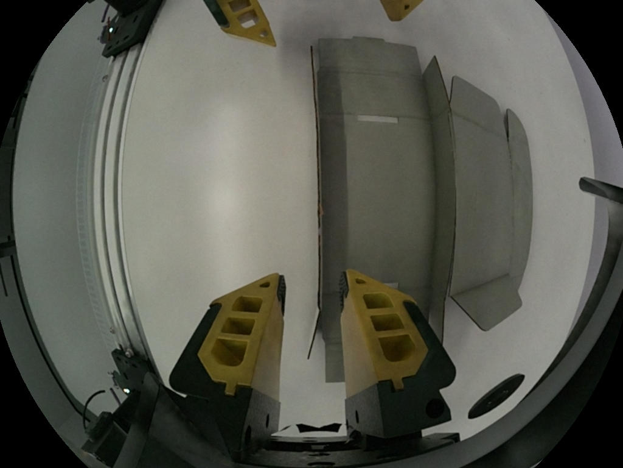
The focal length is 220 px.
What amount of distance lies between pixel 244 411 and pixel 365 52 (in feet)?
0.782

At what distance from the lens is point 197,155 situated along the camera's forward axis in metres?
0.171

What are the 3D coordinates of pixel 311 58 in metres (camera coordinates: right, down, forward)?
(0.000, -0.119, 0.119)

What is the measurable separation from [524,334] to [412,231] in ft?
0.846

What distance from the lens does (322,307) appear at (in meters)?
0.179

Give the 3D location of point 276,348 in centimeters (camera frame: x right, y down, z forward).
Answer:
(-1.5, 4.9, 8.5)

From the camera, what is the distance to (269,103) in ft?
0.532

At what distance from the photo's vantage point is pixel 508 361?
19.2cm

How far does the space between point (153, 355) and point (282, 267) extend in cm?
22.6

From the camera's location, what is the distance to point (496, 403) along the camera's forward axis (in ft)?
0.041

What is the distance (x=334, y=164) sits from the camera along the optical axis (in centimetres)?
16.6

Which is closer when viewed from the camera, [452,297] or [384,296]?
[384,296]

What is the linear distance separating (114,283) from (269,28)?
318 millimetres

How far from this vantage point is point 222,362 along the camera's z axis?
0.207 feet

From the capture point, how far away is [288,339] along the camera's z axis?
192mm

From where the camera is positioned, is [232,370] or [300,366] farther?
[300,366]

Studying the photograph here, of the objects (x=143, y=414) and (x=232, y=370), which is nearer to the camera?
(x=143, y=414)

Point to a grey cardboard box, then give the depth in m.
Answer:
(429,167), 0.162 m
